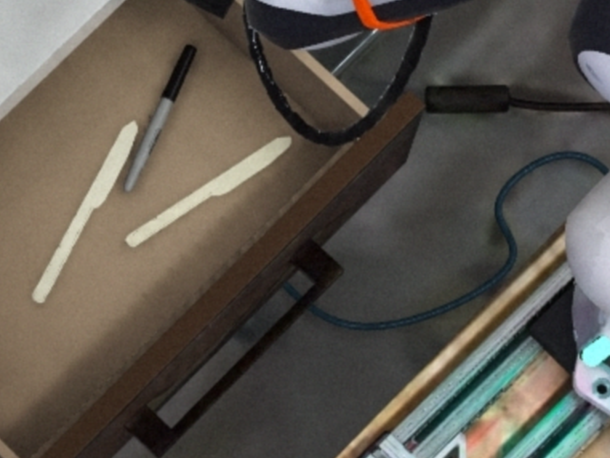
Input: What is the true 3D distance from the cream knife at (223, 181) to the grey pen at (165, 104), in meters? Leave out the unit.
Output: 0.08
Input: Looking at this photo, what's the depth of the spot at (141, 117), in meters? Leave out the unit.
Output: 2.63
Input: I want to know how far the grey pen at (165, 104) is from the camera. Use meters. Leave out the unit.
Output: 2.62
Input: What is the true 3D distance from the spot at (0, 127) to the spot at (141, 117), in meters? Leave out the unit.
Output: 0.12
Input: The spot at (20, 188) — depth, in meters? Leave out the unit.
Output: 2.61
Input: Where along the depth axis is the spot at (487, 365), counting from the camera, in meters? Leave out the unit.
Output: 2.50
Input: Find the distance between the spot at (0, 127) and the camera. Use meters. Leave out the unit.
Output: 2.62
